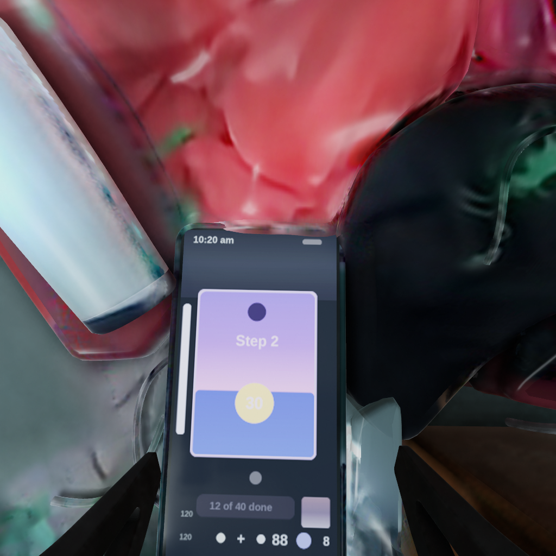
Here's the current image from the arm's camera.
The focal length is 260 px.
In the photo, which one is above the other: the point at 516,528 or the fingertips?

the fingertips

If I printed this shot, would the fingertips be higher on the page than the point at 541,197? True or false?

false

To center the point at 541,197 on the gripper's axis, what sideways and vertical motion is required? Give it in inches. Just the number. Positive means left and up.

(-2.9, +3.7)

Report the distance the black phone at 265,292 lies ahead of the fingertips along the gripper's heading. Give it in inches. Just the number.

1.7

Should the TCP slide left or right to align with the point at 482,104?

right

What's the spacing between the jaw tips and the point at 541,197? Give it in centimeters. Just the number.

12.0

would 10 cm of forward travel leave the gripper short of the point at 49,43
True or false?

false

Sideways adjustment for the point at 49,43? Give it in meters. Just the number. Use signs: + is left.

+0.085

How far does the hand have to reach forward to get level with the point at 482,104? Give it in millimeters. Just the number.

23

